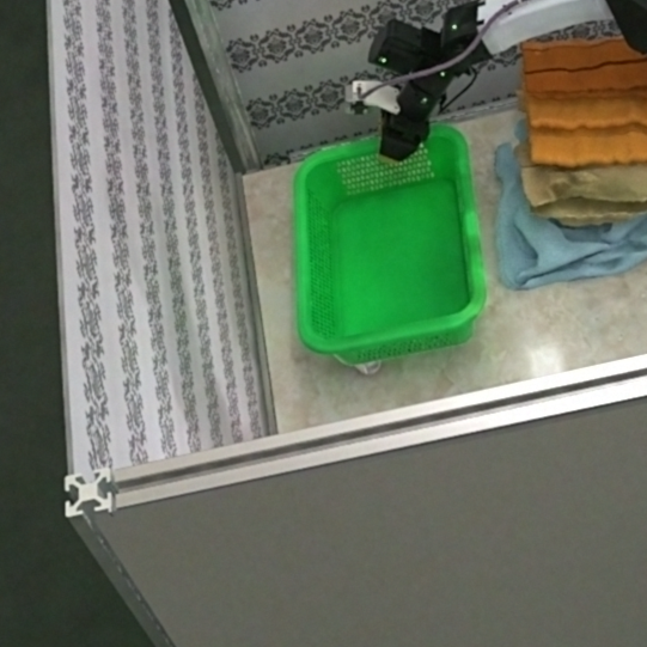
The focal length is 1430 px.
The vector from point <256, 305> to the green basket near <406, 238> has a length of 0.8 feet.
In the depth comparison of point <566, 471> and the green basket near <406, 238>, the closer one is point <566, 471>.
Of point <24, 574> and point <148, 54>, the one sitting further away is point <24, 574>.
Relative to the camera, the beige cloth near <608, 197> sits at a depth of 6.7 feet.
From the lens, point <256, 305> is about 7.3 feet away.
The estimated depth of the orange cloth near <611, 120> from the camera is 6.9 feet.
